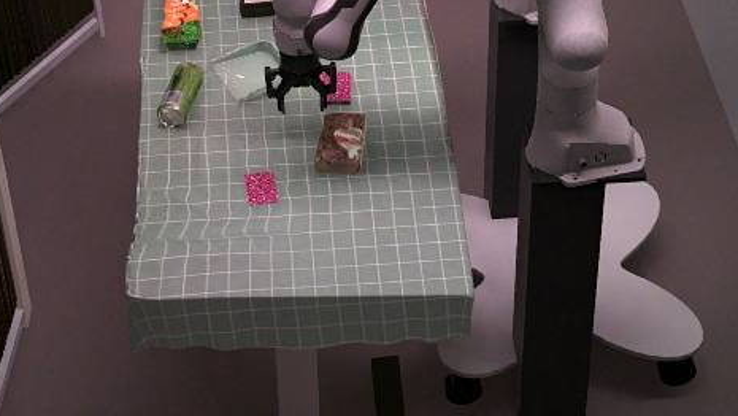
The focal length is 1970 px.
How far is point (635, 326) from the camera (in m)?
4.193
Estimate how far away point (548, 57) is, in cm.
360.5
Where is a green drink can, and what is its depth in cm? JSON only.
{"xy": [183, 91], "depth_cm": 387.3}
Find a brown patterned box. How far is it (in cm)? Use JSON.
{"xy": [348, 129], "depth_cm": 379.7}
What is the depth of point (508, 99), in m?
4.233
